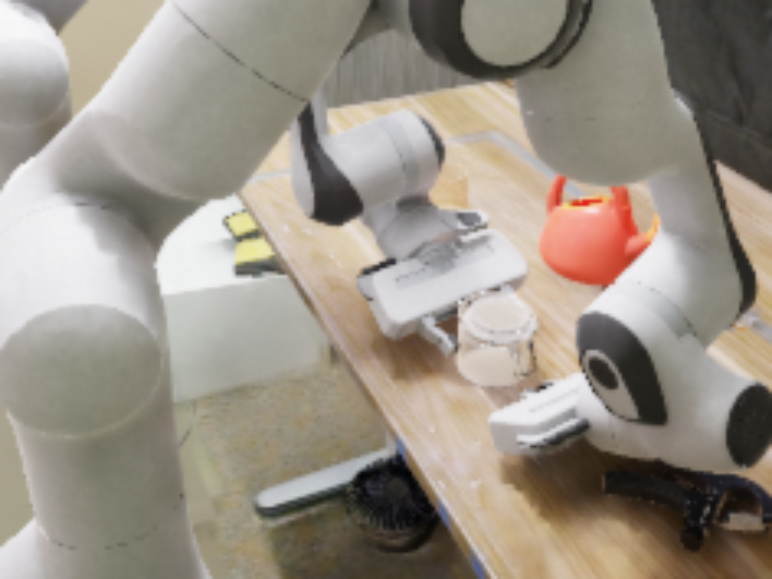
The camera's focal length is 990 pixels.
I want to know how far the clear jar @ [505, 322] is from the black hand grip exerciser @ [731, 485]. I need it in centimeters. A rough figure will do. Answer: Roughly 27 centimeters.
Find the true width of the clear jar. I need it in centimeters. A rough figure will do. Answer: Roughly 8 centimeters.
